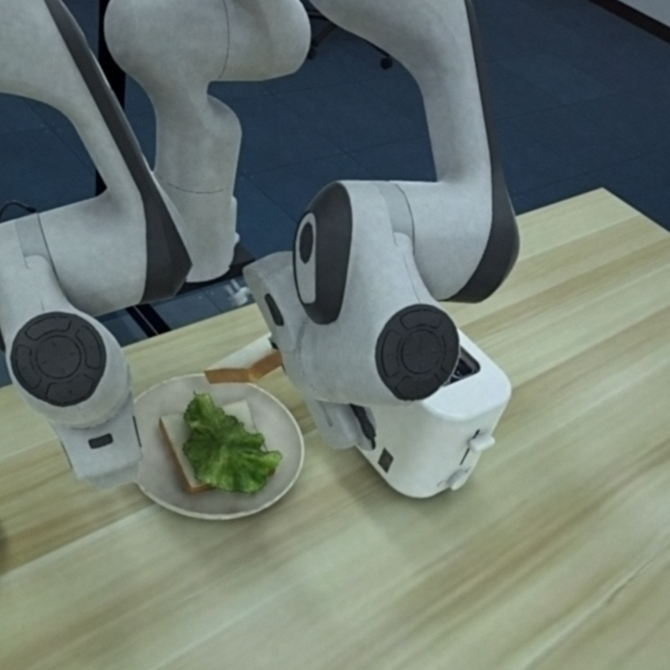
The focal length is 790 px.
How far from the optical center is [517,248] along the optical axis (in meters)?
0.65

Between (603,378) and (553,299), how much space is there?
7.42 inches

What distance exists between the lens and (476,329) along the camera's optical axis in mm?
1251

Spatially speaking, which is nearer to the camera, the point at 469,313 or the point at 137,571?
the point at 137,571

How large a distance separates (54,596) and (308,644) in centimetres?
25.8

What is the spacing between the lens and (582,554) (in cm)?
96.1

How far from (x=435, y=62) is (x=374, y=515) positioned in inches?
20.51

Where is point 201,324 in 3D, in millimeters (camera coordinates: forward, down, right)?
(1116, -14, -188)

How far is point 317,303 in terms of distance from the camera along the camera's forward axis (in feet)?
1.98

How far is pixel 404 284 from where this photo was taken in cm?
57.3

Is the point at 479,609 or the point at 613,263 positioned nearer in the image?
the point at 479,609

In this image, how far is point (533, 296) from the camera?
4.450 feet

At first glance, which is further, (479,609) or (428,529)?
(428,529)

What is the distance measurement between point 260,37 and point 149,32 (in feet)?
0.43

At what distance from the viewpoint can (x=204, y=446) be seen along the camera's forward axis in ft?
2.96

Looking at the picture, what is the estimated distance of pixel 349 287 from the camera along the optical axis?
0.59 metres

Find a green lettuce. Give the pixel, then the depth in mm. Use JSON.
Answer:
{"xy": [217, 443], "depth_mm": 899}

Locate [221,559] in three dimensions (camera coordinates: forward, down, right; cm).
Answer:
(84.3, 24.3, -12.2)
